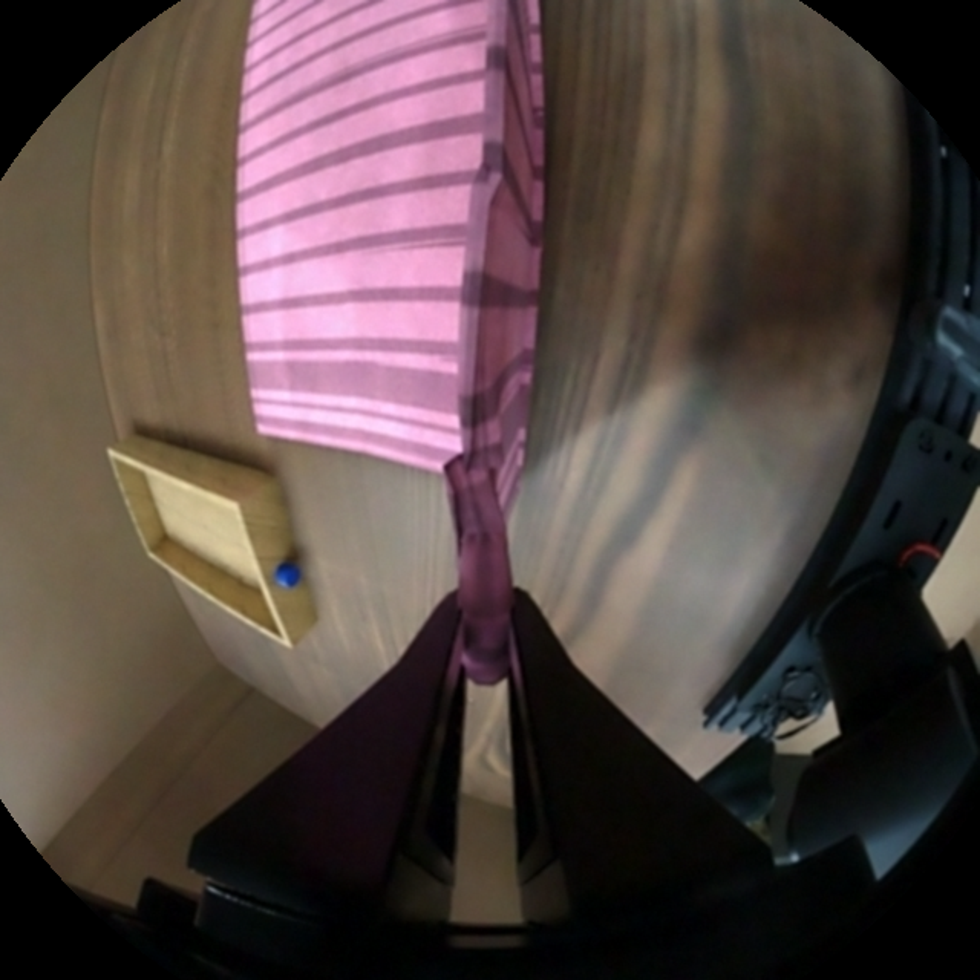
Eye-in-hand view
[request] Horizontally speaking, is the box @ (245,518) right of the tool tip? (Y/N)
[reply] N
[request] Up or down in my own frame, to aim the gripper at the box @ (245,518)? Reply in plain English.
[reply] You'd move down.
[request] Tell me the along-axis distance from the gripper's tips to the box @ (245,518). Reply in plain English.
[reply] I'd say 13.8 centimetres.
